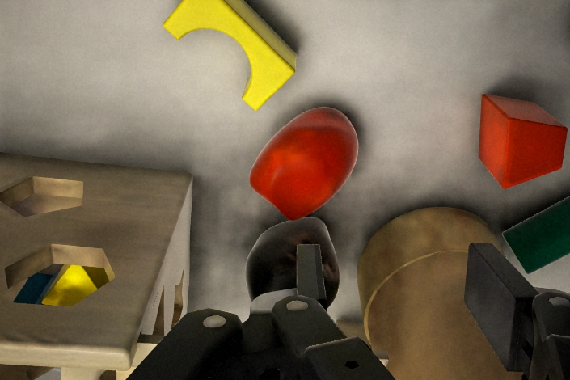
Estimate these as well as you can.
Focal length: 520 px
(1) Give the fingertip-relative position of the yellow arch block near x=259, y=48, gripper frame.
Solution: 4.8 cm left / 6.6 cm up / 10.4 cm forward
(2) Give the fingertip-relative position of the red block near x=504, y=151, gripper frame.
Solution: 7.8 cm right / 1.4 cm up / 10.9 cm forward
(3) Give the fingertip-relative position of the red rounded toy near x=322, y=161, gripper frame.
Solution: 1.8 cm left / 1.1 cm up / 10.3 cm forward
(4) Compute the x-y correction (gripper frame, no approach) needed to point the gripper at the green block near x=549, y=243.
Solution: 12.2 cm right / 4.9 cm down
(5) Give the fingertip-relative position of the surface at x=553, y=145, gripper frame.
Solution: 10.3 cm right / 1.7 cm up / 10.7 cm forward
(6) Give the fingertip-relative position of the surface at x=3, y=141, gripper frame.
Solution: 19.8 cm left / 1.4 cm up / 14.3 cm forward
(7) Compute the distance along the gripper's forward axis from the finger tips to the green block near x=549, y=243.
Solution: 13.4 cm
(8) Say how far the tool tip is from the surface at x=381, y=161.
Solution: 15.3 cm
